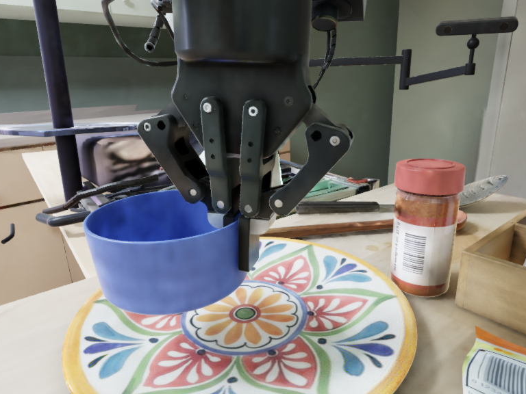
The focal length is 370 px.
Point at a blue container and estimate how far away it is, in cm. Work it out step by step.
Pixel: (189, 266)
Edge pixels: (93, 264), (238, 240)
Span in the image = sqrt((238 - 93)^2 + (264 - 240)^2) = 147 px
Real span: about 8.6 cm
Depth = focal length * real span / span in the image = 370 * 8.6 / 147 = 21.6 cm
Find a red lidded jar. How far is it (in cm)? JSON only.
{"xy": [431, 245], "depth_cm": 31.6}
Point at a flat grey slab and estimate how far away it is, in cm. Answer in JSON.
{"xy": [114, 126], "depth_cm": 73.1}
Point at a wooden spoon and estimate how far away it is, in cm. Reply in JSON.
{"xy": [279, 232], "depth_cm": 45.9}
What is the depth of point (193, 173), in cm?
24.6
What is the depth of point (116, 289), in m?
0.22
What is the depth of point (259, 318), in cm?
30.4
